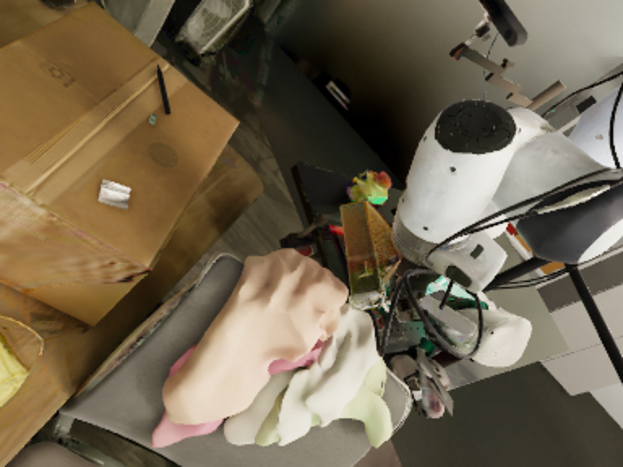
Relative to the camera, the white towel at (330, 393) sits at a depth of 61.1 centimeters.
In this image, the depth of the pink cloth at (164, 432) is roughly 67.0 centimeters.
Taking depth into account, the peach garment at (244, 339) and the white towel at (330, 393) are 14.7 centimeters apart.
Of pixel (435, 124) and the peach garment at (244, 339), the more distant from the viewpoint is the peach garment at (244, 339).
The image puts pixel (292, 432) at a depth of 63.4 centimeters.
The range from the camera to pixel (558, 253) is 40.4 centimeters.
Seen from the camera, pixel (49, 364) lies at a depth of 69.3 centimeters.
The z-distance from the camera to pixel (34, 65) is 65.5 centimeters.
